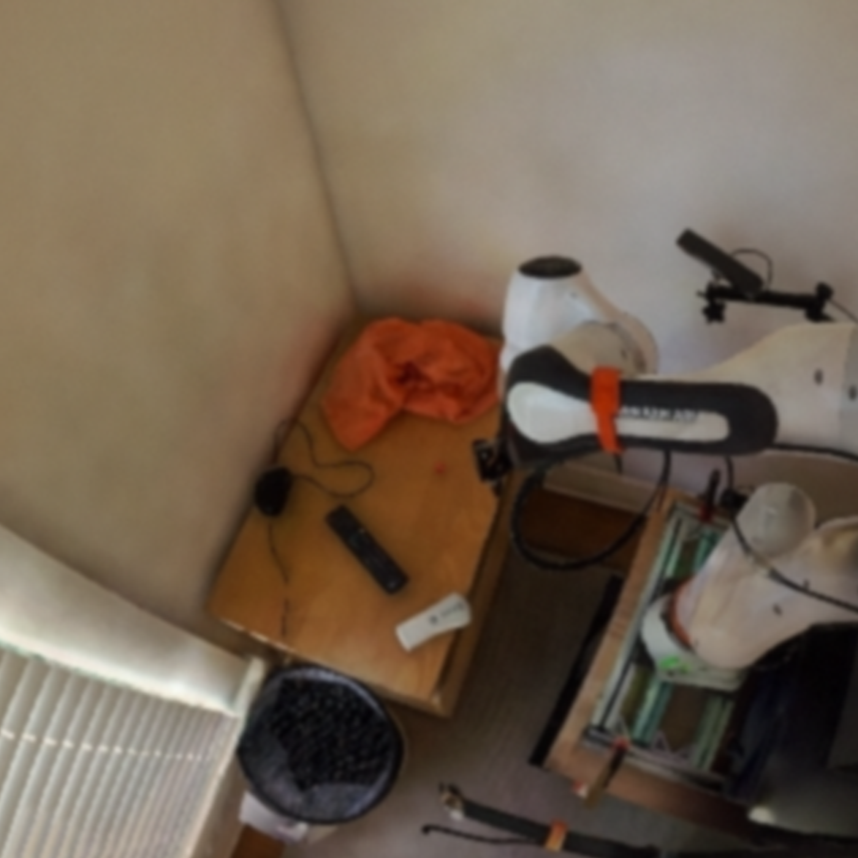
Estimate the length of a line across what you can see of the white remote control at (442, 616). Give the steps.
Physical size ≈ 13.5 cm
Endpoints: (399, 636), (469, 604)
Apparent size = sqrt((469 - 399)^2 + (636 - 604)^2) = 77 px
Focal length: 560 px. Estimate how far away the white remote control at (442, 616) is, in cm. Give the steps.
Distance = focal length * physical size / apparent size = 560 * 13.5 / 77 = 98.2 cm
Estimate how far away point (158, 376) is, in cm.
82.3
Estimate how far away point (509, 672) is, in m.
1.58
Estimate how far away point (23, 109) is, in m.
0.46
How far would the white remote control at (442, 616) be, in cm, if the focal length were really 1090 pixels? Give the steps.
Distance = focal length * physical size / apparent size = 1090 * 13.5 / 77 = 191.1 cm
